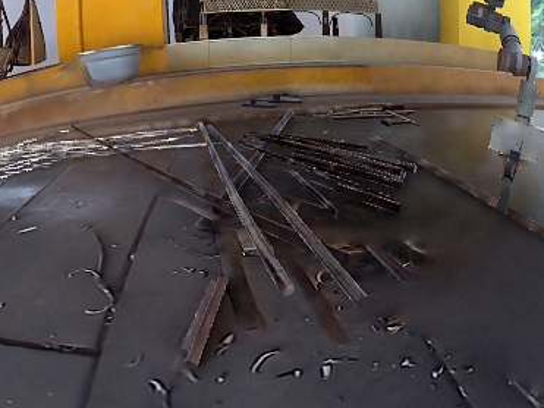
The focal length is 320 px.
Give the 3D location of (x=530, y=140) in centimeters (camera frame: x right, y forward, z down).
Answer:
(61.2, 58.2, -13.6)

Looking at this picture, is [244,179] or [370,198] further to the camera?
[244,179]

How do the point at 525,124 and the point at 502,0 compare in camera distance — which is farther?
the point at 502,0

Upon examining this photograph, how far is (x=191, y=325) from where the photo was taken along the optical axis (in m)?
0.44

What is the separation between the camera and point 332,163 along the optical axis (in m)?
0.96

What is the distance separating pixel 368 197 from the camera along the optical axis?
75.3cm

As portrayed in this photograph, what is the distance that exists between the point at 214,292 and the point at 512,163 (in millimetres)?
707

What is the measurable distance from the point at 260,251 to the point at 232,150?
1.975ft

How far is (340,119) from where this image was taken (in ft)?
5.17

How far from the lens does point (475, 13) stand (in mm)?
711

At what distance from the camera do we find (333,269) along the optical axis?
450 mm

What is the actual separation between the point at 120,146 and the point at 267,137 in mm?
698

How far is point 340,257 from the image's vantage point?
1.720 ft

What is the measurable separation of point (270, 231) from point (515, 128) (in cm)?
62.2

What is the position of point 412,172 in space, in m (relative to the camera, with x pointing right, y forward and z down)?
(0.429, 0.917, -0.090)

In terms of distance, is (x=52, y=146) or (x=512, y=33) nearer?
(x=512, y=33)

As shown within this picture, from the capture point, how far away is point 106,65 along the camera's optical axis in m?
1.60
